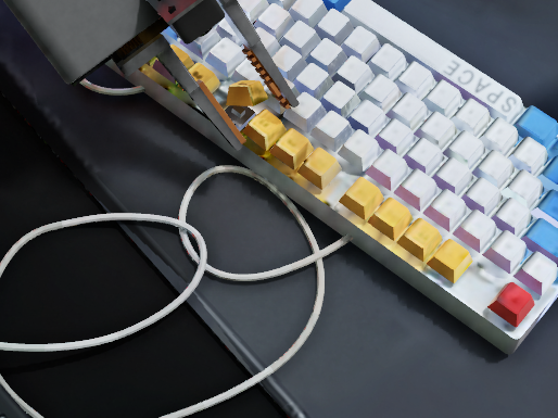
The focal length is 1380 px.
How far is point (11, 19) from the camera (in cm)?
79.4
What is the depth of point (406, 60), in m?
0.752
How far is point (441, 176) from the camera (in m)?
0.704
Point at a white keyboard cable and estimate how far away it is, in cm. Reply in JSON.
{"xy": [189, 193], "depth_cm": 73.3}
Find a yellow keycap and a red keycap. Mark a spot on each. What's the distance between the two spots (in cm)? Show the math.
Yellow keycap: pixel (256, 127), depth ≈ 71.4 cm
Red keycap: pixel (515, 308), depth ≈ 66.2 cm
Gap across the image ≈ 15.1 cm
Depth gap = 71.4 − 66.2 = 5.2 cm
Straight-line distance = √(gap across the image² + depth gap²) = √(15.1² + 5.2²) = 16.0 cm
